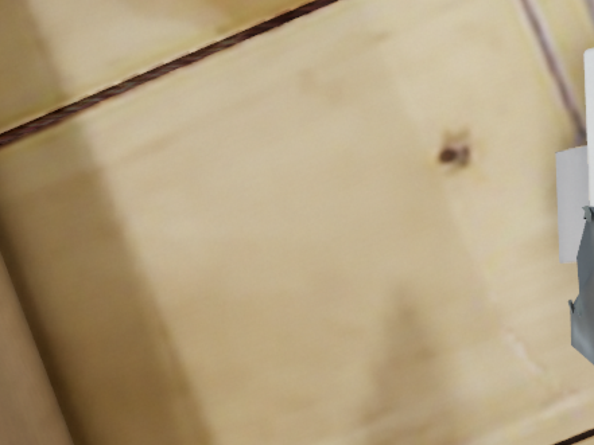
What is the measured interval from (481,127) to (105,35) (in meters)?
0.087

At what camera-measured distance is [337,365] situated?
0.269 metres

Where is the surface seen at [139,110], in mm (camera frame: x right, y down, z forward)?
(-36, -25, 275)

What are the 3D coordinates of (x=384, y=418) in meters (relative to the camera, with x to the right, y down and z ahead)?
(0.019, 0.043, 0.268)

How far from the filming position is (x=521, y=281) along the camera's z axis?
270mm

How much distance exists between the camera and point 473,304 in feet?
0.886

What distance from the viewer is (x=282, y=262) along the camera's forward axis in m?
0.271

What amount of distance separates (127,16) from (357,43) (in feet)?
0.174

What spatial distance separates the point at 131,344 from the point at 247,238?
35mm

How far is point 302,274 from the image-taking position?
27.1 cm

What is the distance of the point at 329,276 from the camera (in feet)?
0.889

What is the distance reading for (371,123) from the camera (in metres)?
0.274

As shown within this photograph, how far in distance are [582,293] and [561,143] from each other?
19.6cm

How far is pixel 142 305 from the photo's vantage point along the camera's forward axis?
0.271m

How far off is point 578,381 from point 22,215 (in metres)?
0.129

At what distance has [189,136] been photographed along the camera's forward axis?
0.274m

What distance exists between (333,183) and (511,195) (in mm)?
39

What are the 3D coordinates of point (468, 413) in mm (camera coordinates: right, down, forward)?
(37, 42, 268)
